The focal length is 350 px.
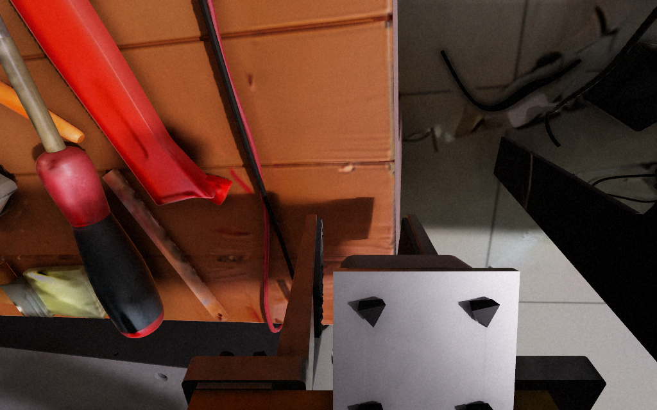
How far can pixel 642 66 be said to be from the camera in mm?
402

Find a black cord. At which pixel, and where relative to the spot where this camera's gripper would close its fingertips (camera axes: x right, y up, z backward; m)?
[508,100], offset (0.224, 0.153, -0.309)

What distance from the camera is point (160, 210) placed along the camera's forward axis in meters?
0.195

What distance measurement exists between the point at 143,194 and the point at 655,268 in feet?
1.102

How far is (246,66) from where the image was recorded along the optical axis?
14.5 cm

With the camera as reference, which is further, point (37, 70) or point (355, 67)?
point (37, 70)

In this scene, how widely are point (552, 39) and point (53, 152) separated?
0.516 metres

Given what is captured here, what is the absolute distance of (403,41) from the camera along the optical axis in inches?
17.81

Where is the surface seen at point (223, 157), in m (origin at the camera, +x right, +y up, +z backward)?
(-0.051, 0.023, -0.171)

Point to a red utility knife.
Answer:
[140,133]

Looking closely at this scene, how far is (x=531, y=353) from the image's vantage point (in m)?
0.726

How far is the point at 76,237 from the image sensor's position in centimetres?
18.0

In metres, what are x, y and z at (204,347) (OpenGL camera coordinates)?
(-0.118, -0.136, -0.333)

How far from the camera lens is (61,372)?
0.350 meters

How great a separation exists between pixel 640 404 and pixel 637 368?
0.442ft

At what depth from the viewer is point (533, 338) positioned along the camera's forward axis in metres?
0.702

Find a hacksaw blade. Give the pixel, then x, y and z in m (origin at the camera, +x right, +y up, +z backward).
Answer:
(163, 239), at (-0.096, -0.020, -0.203)

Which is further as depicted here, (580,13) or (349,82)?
(580,13)

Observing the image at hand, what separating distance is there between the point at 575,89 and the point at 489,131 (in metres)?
0.111
